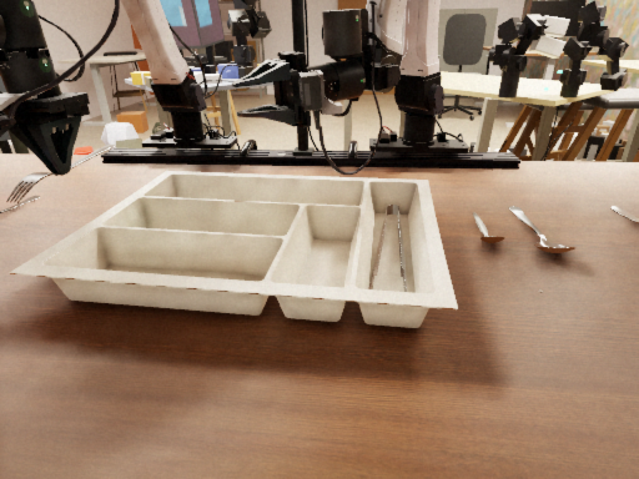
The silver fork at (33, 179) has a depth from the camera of 52.2 cm.
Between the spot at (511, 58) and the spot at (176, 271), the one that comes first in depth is the spot at (176, 271).
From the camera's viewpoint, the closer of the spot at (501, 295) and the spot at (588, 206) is the spot at (501, 295).
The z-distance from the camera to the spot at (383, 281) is 48.2 cm.
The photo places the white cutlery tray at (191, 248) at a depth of 50.2 cm.
